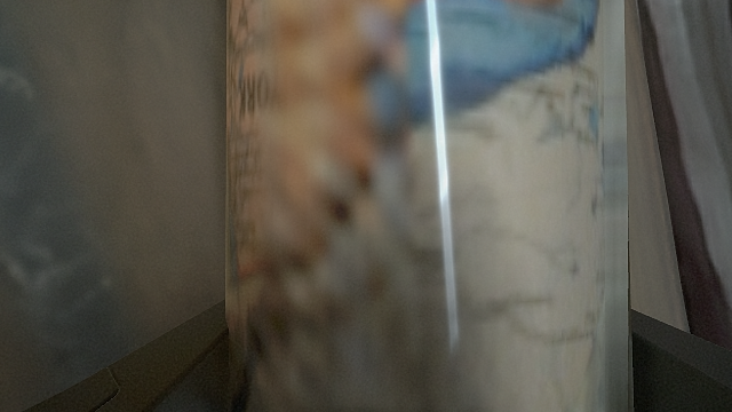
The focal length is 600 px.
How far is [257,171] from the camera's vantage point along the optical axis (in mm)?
82

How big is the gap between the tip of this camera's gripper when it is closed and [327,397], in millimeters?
39

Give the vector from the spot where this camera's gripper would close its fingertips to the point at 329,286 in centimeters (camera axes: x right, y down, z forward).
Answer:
(-1.2, -1.2, -3.7)

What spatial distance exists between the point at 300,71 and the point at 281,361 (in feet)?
0.12

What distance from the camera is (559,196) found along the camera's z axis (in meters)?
0.08

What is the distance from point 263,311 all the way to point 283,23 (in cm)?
3.8

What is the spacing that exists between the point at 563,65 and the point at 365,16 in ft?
0.09

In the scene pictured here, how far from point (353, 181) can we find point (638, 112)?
0.25 metres

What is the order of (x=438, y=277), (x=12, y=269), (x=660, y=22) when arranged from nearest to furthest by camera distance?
(x=438, y=277) < (x=12, y=269) < (x=660, y=22)

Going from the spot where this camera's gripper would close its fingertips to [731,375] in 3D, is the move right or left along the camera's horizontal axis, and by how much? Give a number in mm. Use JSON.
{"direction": "right", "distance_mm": 38}

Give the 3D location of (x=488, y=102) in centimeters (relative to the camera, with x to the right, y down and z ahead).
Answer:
(1.5, -1.3, 7.4)

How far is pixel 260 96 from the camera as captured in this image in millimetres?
82

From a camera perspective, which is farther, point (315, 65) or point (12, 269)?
point (12, 269)

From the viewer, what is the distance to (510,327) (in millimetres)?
74

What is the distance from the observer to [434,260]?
7.2 cm

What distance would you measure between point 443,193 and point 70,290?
0.283 ft

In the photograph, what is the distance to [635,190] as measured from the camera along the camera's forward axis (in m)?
0.28

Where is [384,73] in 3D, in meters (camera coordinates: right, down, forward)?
(0.002, -0.016, 0.074)

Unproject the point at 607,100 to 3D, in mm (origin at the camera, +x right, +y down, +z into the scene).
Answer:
(36, -16, 89)

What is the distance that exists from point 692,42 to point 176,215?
23.9 centimetres

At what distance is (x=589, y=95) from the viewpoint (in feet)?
0.28

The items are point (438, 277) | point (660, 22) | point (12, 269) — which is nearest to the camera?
point (438, 277)

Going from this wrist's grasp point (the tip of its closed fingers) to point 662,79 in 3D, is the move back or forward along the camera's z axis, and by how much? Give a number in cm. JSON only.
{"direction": "forward", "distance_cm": 17.1}

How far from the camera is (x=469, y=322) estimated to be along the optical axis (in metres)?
0.07

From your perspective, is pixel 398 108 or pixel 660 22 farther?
pixel 660 22

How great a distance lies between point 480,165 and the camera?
0.07 m
